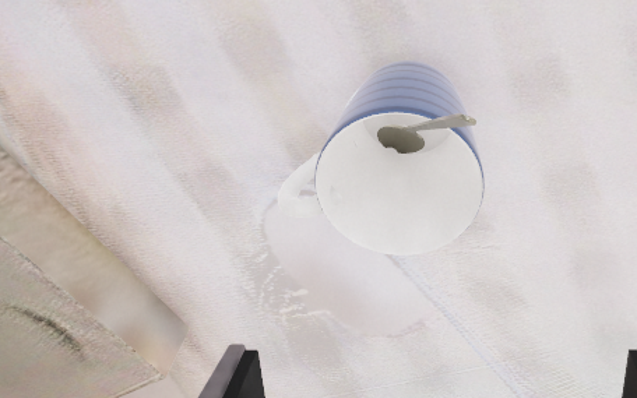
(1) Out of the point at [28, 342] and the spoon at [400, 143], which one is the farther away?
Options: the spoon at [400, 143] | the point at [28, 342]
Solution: the point at [28, 342]
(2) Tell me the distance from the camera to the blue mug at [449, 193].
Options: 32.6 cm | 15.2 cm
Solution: 32.6 cm
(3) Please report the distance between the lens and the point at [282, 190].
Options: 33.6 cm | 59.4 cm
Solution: 33.6 cm
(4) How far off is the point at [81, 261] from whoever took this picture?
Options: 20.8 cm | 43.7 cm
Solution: 43.7 cm
